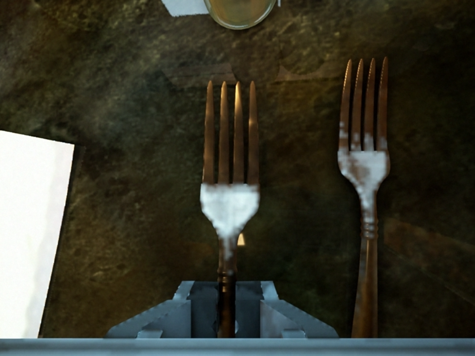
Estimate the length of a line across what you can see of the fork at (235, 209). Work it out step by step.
Actual span ≈ 2.3 cm
Edge pixels: (201, 209), (257, 209)
Span in pixels = 257 - 201 = 56 px
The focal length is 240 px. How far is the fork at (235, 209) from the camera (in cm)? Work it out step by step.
Depth = focal length * actual span / span in pixels = 240 * 2.3 / 56 = 9.9 cm
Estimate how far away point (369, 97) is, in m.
0.13
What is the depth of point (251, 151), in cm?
10.0
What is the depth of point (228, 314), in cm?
9.2
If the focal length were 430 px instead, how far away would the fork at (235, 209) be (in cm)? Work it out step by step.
Depth = focal length * actual span / span in pixels = 430 * 2.3 / 56 = 17.7 cm
